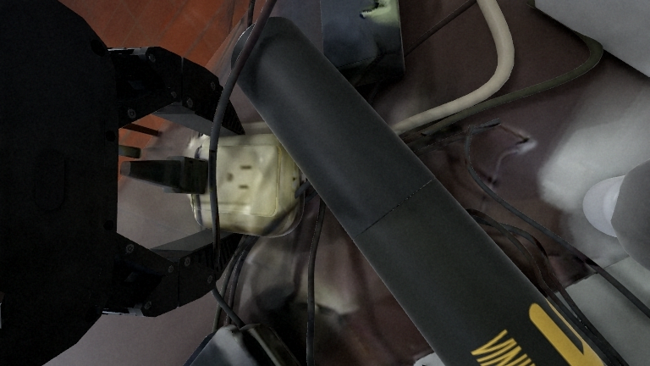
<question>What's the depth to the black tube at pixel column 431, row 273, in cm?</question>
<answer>I'd estimate 8.9 cm.</answer>
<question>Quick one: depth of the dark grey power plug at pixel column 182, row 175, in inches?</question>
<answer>About 6.2 in.</answer>
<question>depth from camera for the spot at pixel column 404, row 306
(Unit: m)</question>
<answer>The depth is 0.102 m.</answer>
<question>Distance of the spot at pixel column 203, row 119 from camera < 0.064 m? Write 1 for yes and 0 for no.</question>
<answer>0</answer>
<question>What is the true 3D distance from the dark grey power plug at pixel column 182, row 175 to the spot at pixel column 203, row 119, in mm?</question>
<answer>About 42 mm.</answer>
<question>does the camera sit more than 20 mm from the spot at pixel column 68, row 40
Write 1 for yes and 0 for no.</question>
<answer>1</answer>
